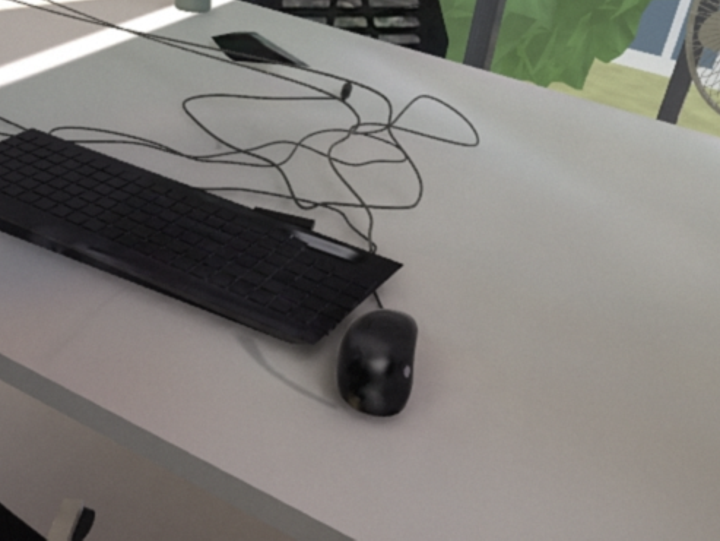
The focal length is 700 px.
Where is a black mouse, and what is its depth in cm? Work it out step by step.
Position in the image: (386, 344)
Edge pixels: (335, 358), (412, 365)
Size in the image = √((412 − 335)² + (365 − 358)²) = 77 px
Physical size ≈ 5.6 cm
Depth = focal length × physical size ÷ size in the image = 700 × 5.6 ÷ 77 = 50.9 cm
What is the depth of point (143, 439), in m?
0.448
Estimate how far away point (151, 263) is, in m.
0.577
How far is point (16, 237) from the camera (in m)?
0.603
